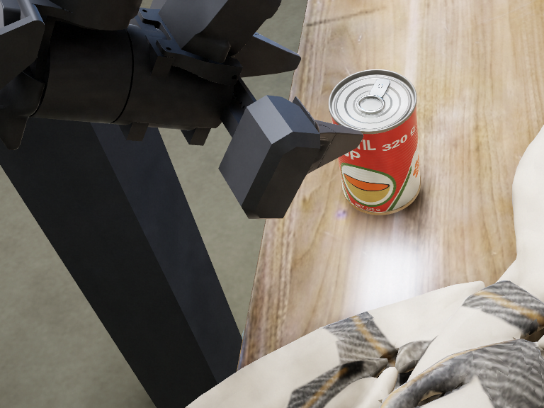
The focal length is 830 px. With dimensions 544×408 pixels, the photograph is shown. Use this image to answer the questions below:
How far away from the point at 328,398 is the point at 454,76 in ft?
1.156

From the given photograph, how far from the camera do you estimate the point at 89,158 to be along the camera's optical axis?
95.2cm

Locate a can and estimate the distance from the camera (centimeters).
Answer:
(385,129), 61.0 centimeters

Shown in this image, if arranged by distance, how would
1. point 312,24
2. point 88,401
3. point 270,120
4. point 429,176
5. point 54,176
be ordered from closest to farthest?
point 270,120 < point 429,176 < point 312,24 < point 54,176 < point 88,401

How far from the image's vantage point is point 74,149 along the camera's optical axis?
94.2 cm

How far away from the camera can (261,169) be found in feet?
1.455

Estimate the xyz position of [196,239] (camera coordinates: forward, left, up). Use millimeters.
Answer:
(1273, 116, -55)

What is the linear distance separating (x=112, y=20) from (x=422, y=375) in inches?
11.72

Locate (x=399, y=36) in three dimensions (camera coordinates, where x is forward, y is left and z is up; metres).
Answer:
(0.822, -0.126, 0.166)

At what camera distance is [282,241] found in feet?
2.259

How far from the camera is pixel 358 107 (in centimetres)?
63.0

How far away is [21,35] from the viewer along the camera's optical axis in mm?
387

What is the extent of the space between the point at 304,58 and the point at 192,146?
47.28 inches

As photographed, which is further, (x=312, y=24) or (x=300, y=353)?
(x=312, y=24)

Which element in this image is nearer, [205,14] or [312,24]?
[205,14]

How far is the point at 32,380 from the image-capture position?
167.1cm

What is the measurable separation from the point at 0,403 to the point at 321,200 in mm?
1178

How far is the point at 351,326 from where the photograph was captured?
1.996 feet
